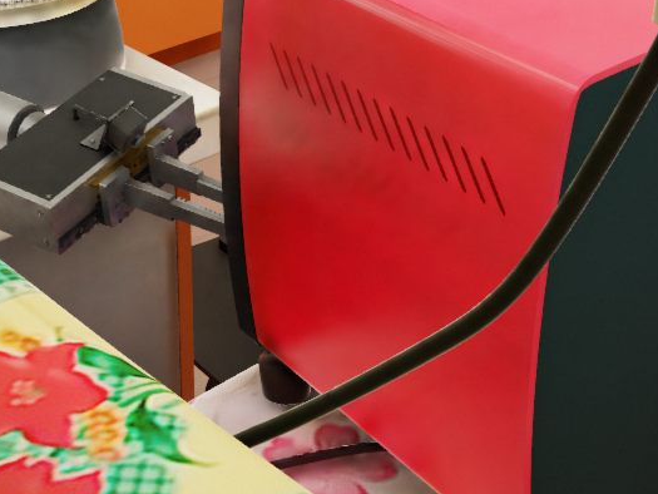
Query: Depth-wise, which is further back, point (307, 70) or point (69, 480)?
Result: Point (307, 70)
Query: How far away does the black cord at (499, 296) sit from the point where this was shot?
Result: ~53.1 centimeters
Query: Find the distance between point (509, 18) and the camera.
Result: ~72.2 centimeters
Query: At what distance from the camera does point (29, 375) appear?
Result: ~59.1 centimeters
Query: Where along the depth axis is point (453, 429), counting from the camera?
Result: ~80.7 centimeters
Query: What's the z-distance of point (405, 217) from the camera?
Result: ~78.0 centimeters
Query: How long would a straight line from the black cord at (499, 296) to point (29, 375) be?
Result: ~19.8 centimeters
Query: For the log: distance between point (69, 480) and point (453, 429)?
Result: ~31.7 centimeters
